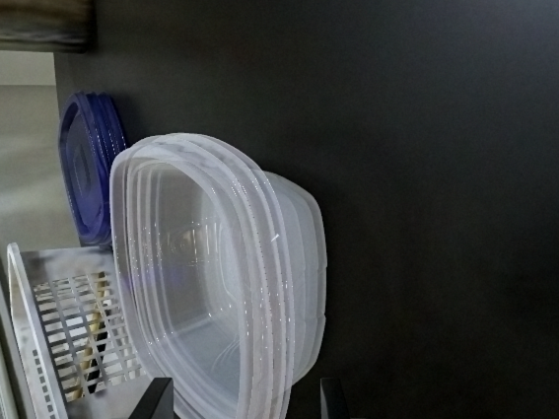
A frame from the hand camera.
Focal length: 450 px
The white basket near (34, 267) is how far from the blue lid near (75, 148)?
15.3 cm
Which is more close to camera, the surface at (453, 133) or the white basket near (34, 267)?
the surface at (453, 133)
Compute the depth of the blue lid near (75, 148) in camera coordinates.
57.3 cm
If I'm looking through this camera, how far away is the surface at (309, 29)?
24.9 cm
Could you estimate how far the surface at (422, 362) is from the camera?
22.3 cm
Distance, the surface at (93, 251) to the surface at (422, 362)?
49.3 cm
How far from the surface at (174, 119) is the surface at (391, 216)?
24.7 cm
